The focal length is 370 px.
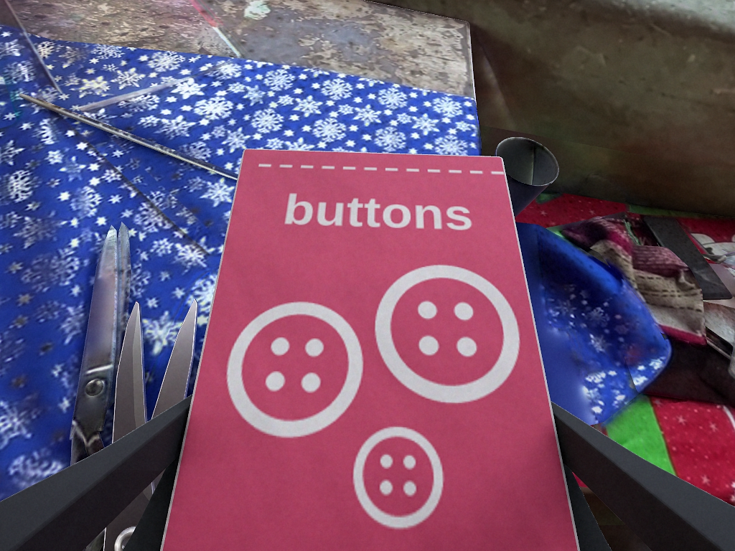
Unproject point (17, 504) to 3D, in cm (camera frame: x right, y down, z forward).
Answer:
(-5.4, 3.5, 5.7)

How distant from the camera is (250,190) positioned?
11.9 cm

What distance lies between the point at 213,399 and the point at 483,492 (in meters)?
0.066

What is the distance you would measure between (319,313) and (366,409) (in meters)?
0.028

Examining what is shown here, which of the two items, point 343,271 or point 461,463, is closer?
point 461,463

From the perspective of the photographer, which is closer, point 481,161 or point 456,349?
point 456,349

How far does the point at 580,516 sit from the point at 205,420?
0.091 m

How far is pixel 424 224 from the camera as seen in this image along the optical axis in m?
0.113

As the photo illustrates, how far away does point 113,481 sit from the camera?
0.066 m

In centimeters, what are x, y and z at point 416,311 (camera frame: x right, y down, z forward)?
(1.3, 1.0, 10.1)

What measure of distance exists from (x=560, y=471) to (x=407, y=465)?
3.5 cm

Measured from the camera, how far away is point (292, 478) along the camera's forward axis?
8.3cm

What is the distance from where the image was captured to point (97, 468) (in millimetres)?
66

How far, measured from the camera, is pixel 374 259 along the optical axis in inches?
4.25

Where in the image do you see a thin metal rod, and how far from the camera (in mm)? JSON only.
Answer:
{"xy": [186, 156], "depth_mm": 256}

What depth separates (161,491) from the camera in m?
0.089

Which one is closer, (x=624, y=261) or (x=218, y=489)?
(x=218, y=489)

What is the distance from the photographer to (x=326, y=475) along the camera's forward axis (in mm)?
83
